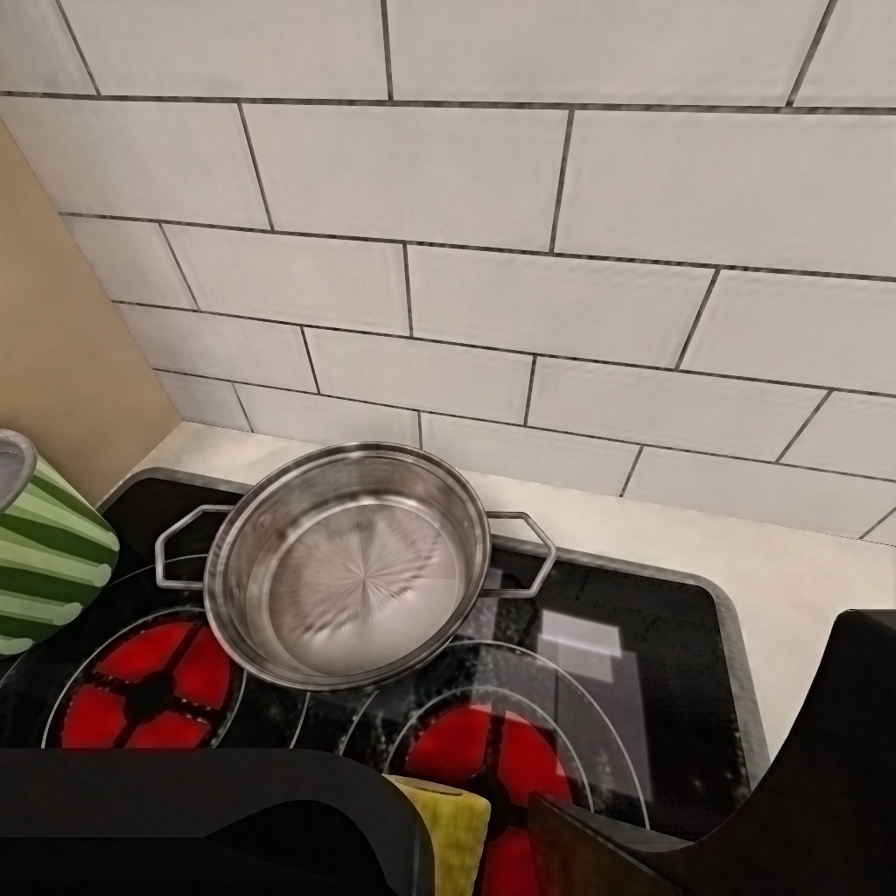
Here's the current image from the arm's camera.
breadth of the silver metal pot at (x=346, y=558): 0.10 metres
